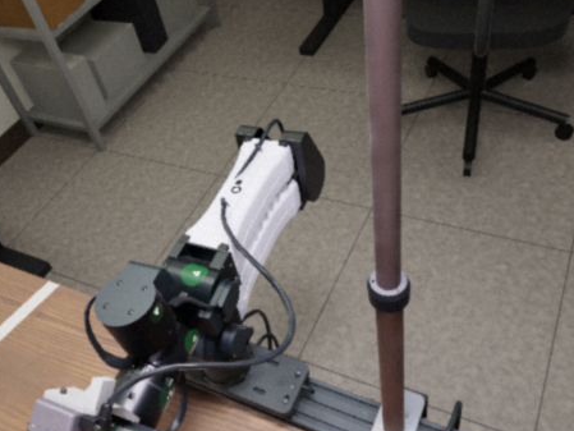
[INFO] closest to lens, the spot at x=175, y=227 or the spot at x=376, y=182: the spot at x=376, y=182
[INFO] camera range to the spot at x=311, y=320: 1.68 meters
[INFO] viewer distance to the spot at x=336, y=251: 1.85 meters
[INFO] distance to the spot at x=350, y=203 minus distance to the spot at x=486, y=307: 0.35 meters
